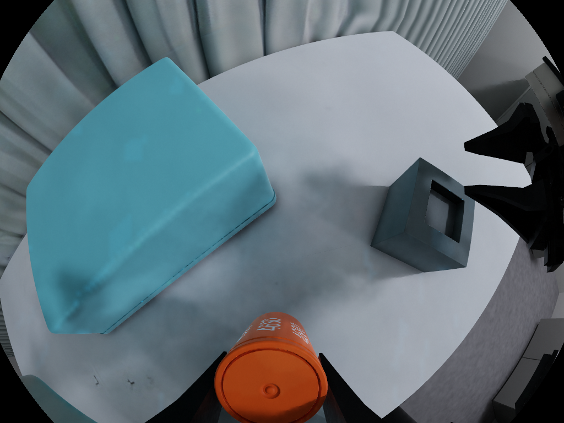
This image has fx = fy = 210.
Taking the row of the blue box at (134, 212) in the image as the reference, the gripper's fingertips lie below it.
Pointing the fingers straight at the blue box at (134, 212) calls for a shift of 4in to the left and 2in up.
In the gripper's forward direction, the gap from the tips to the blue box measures 3in.
